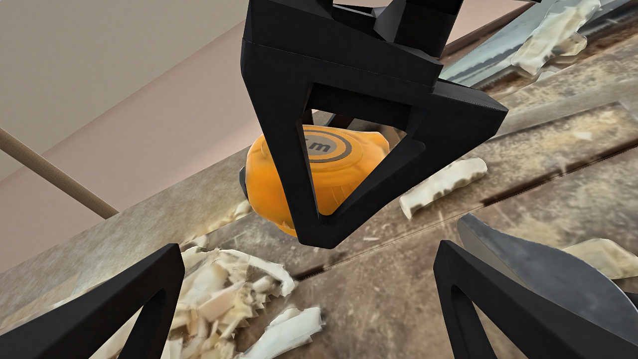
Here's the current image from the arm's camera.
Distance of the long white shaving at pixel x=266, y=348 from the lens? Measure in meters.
0.284 m

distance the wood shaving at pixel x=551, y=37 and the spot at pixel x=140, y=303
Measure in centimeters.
52.3 cm

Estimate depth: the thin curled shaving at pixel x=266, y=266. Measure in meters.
0.346 m

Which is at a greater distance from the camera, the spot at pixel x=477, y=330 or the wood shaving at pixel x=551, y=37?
the wood shaving at pixel x=551, y=37

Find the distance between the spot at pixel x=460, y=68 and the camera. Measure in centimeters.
48.1 cm

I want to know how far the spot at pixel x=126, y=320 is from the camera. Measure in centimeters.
8.1 cm

